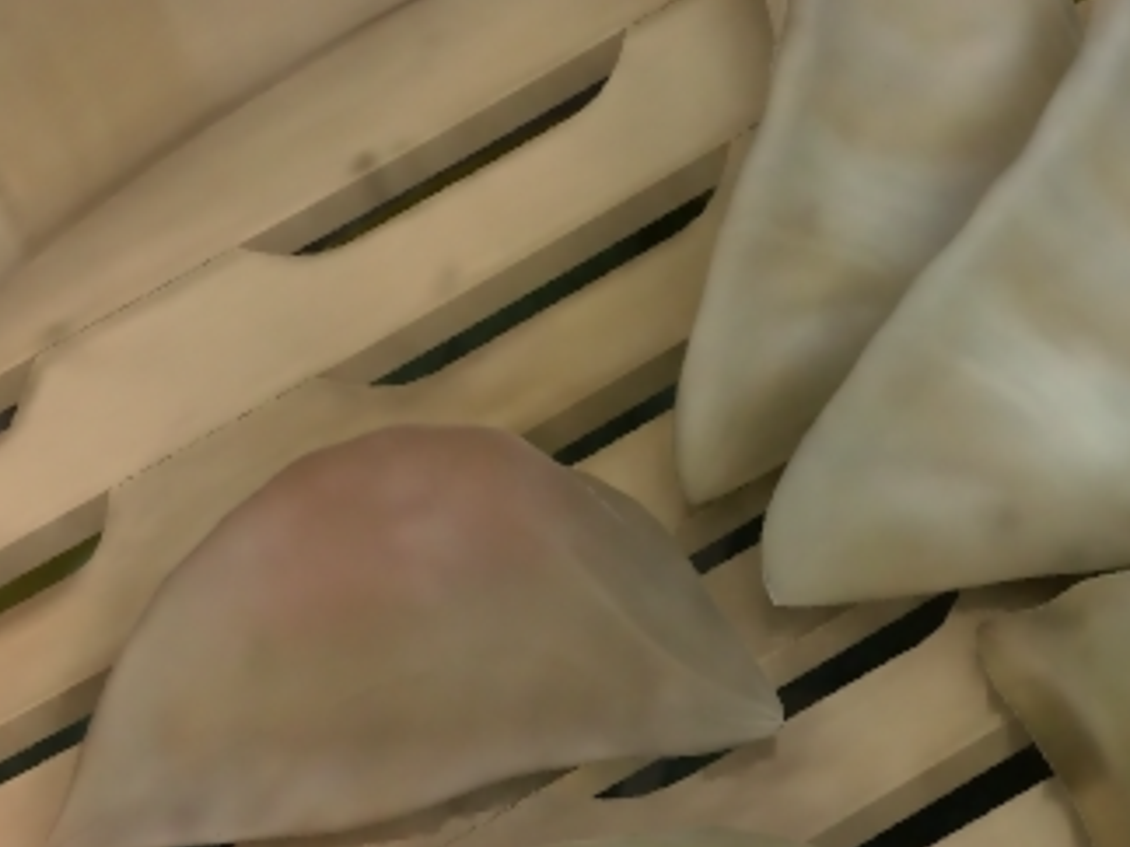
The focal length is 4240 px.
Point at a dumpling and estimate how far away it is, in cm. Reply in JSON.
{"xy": [323, 631], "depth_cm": 27.1}
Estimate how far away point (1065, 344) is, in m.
0.260
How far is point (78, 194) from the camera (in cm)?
31.5
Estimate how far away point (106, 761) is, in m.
0.275
